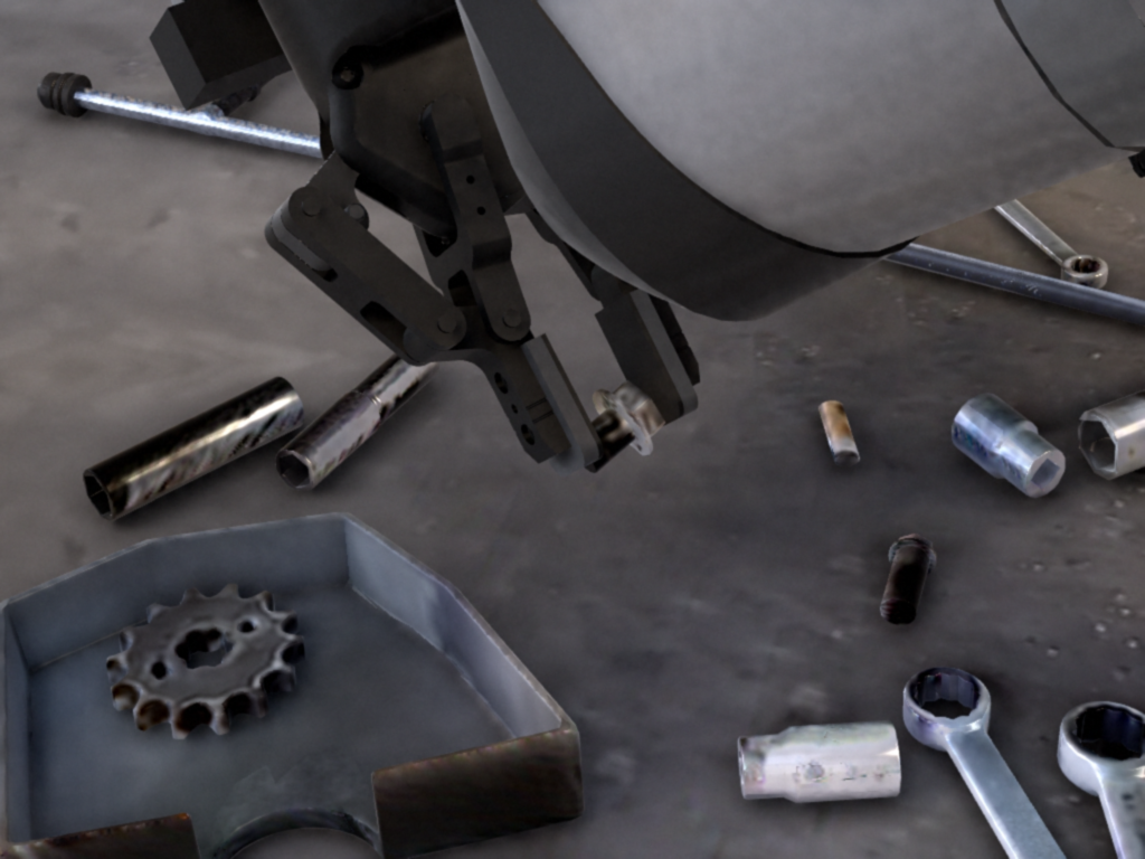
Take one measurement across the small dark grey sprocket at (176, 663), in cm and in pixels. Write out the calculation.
Actual span ≈ 5.8 cm
Edges: (107, 672), (305, 649)
Span in pixels = sqrt((305 - 107)^2 + (672 - 649)^2) = 199 px
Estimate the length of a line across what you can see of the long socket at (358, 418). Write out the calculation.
Actual span ≈ 1.6 cm
Edges: (340, 398), (372, 434)
Span in pixels = sqrt((372 - 340)^2 + (434 - 398)^2) = 48 px
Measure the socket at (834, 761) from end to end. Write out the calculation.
Actual span ≈ 4.3 cm
Edges: (739, 768), (899, 757)
Span in pixels = sqrt((899 - 739)^2 + (768 - 757)^2) = 160 px
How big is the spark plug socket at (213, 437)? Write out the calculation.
Actual span ≈ 7.8 cm
Edges: (89, 499), (298, 395)
Span in pixels = sqrt((298 - 89)^2 + (499 - 395)^2) = 233 px
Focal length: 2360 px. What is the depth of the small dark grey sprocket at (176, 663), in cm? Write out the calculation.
Depth = focal length * actual span / span in pixels = 2360 * 5.8 / 199 = 68.8 cm
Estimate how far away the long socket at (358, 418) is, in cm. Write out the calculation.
Depth = focal length * actual span / span in pixels = 2360 * 1.6 / 48 = 78.7 cm
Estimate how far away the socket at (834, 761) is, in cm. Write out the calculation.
Depth = focal length * actual span / span in pixels = 2360 * 4.3 / 160 = 63.4 cm
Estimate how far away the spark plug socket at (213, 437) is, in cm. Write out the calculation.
Depth = focal length * actual span / span in pixels = 2360 * 7.8 / 233 = 79.0 cm
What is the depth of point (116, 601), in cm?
70.5
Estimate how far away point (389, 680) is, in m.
0.69
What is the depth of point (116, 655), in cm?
68.9
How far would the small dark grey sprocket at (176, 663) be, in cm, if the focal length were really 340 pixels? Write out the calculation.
Depth = focal length * actual span / span in pixels = 340 * 5.8 / 199 = 9.9 cm
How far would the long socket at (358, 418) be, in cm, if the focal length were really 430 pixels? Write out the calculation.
Depth = focal length * actual span / span in pixels = 430 * 1.6 / 48 = 14.3 cm
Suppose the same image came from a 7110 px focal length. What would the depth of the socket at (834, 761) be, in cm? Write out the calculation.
Depth = focal length * actual span / span in pixels = 7110 * 4.3 / 160 = 191.1 cm
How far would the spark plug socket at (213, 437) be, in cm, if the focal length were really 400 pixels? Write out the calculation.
Depth = focal length * actual span / span in pixels = 400 * 7.8 / 233 = 13.4 cm
